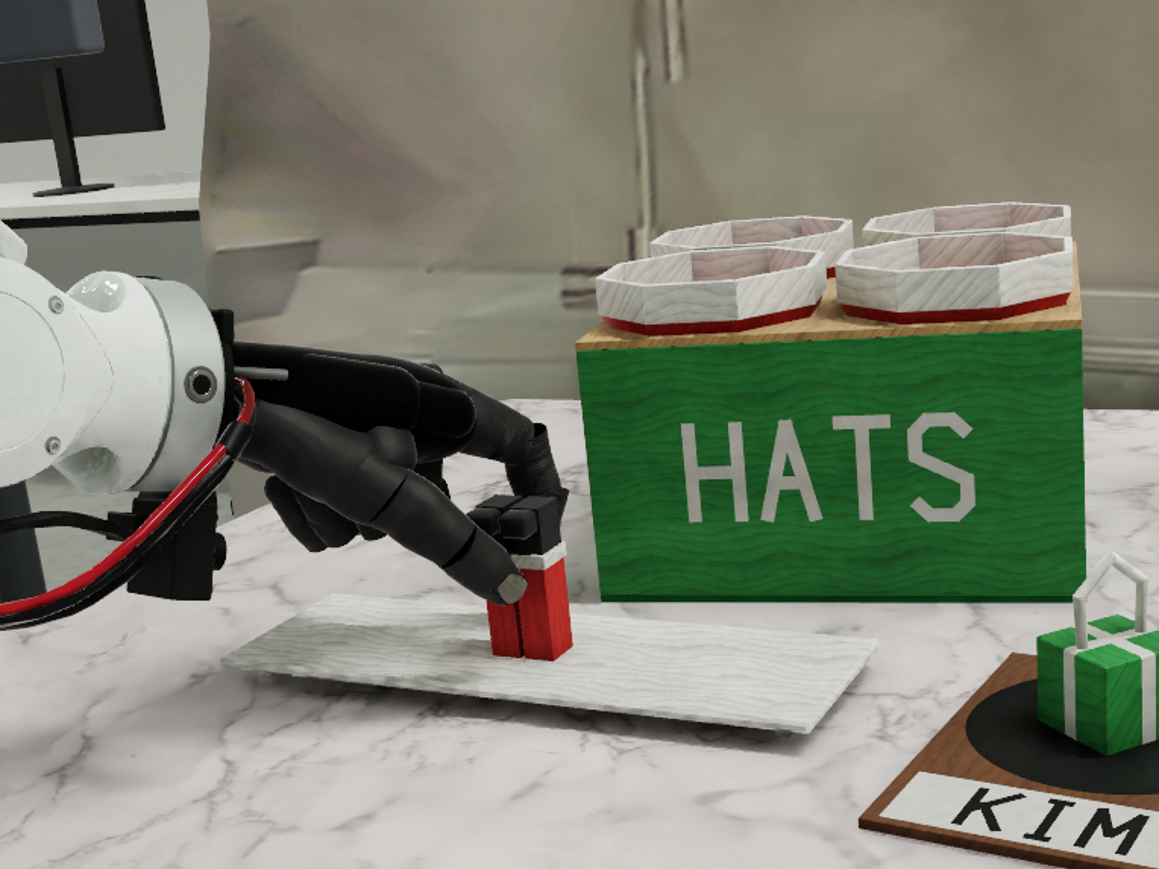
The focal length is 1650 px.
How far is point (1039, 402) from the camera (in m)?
0.711
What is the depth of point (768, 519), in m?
0.758
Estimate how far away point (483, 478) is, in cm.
104.1
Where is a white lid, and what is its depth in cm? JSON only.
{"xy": [531, 640], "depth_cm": 69.2}
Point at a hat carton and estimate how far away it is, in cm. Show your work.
Pixel: (844, 460)
Edges: (587, 459), (1082, 421)
Size in the image = sqrt((1082 - 587)^2 + (459 - 421)^2) = 496 px
Physical size: about 22.3 cm
Depth = focal length * physical size / size in the image = 1650 * 22.3 / 496 = 74.2 cm
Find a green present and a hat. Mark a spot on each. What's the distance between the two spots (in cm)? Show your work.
Green present: pixel (1109, 709), depth: about 57.1 cm
Hat: pixel (1045, 270), depth: about 71.6 cm
Gap across the image: about 17.2 cm
Depth gap = 71.6 - 57.1 = 14.5 cm
Distance = sqrt(gap across the image^2 + depth gap^2) = sqrt(17.2^2 + 14.5^2) = 22.5 cm
